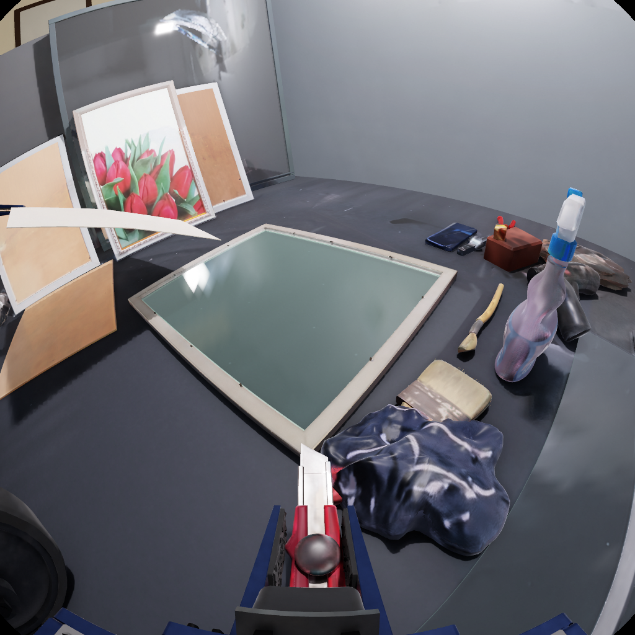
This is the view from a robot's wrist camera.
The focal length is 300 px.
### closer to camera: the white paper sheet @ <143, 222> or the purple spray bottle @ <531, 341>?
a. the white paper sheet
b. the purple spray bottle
b.

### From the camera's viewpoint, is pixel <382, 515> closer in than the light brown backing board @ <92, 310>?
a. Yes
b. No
a.

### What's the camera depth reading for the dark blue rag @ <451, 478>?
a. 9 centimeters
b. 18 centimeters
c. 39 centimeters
b.

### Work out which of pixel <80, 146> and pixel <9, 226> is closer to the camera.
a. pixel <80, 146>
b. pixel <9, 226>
b.

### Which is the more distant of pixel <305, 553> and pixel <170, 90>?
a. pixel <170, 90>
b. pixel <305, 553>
a.

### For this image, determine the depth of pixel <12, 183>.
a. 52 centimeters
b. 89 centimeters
a.

